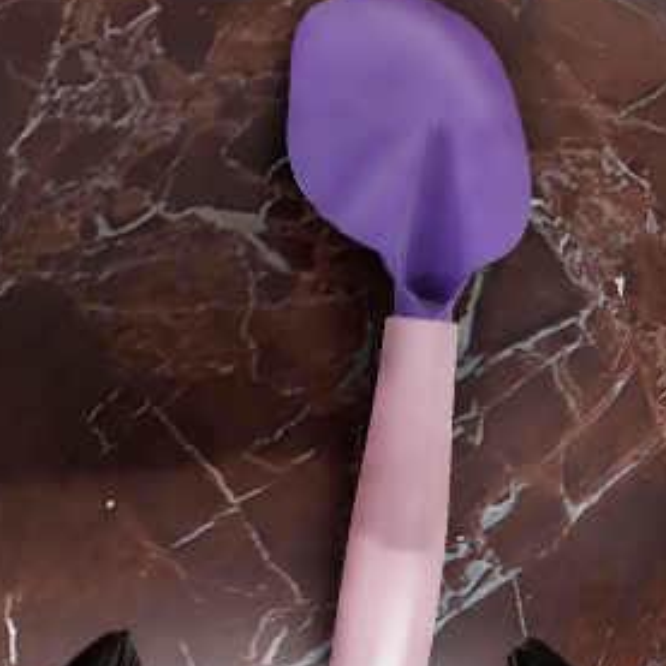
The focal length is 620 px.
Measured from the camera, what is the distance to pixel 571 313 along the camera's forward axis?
7.18 inches

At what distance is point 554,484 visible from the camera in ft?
0.576

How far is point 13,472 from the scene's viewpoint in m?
0.138

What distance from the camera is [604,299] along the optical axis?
187 mm

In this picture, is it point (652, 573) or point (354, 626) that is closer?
point (354, 626)

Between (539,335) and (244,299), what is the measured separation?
0.289 feet

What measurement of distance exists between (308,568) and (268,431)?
0.126 ft

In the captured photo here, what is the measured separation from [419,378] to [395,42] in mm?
90

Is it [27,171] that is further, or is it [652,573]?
[652,573]

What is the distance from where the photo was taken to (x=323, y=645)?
0.154 metres

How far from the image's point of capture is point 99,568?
0.141m

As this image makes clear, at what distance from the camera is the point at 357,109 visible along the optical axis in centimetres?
14.4

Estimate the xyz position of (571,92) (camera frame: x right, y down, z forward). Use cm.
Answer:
(8.3, -8.2, 19.2)

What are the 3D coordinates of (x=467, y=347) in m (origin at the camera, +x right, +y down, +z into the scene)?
(0.038, 0.004, 0.172)

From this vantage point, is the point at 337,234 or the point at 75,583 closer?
the point at 75,583

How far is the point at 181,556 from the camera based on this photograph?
0.481 ft

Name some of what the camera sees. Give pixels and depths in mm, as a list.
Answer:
- purple utensil (426, 171): 146 mm

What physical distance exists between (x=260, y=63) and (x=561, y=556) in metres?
0.173
